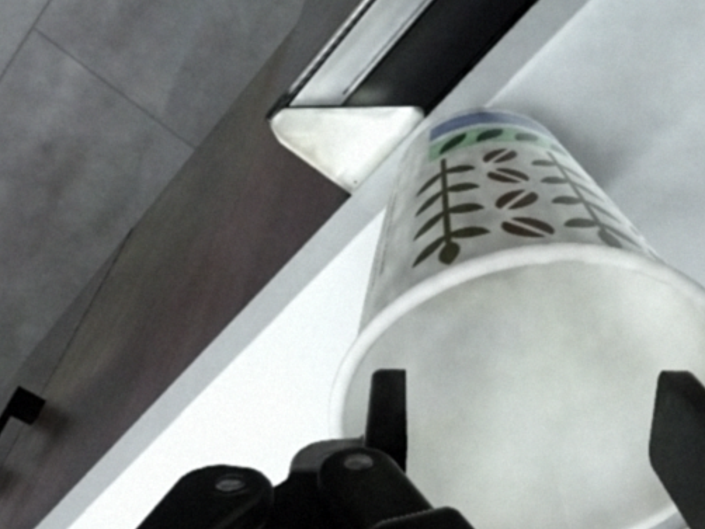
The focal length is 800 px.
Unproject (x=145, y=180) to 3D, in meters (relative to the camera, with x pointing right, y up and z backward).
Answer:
(-0.300, 0.120, -1.214)

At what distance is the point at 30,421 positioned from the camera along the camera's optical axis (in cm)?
72.8

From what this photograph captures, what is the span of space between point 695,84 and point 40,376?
0.84 meters

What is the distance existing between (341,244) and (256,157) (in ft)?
1.11

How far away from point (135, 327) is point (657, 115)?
0.43 m

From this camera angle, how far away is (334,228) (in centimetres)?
30.2

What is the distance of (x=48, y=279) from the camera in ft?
4.30

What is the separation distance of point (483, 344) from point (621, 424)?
0.184 ft

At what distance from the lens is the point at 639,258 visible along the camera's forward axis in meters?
0.14

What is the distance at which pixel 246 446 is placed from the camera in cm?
32.6

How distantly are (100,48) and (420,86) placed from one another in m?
0.92

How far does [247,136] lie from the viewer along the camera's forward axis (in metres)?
0.72

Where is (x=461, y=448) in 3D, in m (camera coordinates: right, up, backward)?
(0.030, -0.050, -0.210)

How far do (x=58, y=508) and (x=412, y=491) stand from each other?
13.23 inches

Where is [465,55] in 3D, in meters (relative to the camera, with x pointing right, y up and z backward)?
(0.041, 0.074, -0.290)

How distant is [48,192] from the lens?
1232 mm

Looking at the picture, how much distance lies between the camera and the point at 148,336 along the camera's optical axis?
0.52 m

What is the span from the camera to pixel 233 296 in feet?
1.30
